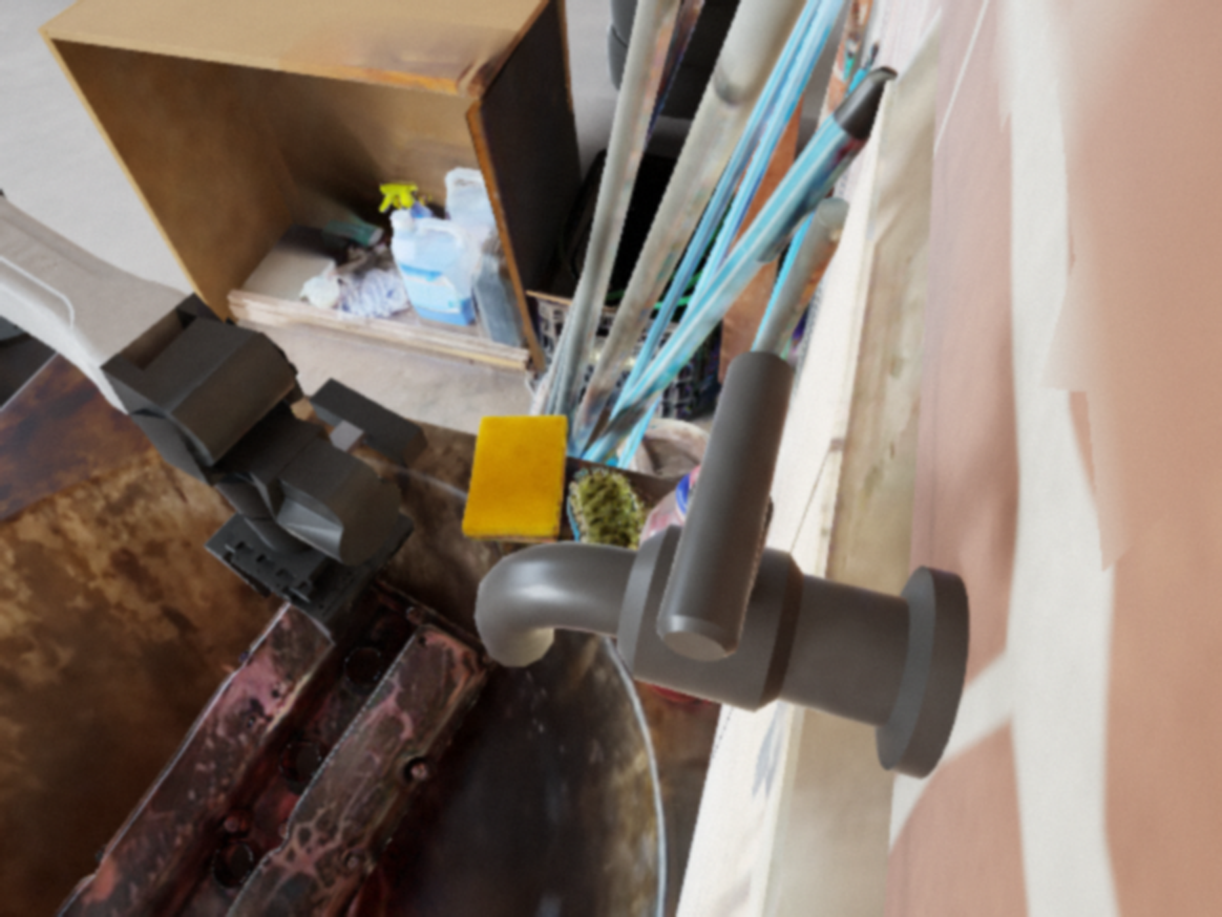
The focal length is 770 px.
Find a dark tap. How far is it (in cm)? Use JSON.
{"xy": [867, 654], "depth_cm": 11.9}
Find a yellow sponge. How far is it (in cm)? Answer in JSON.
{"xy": [520, 474], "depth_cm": 60.7}
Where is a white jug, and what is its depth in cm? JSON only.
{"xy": [428, 241], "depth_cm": 171.9}
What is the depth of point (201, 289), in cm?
189.2
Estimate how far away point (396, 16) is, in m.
1.380
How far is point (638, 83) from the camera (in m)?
0.437
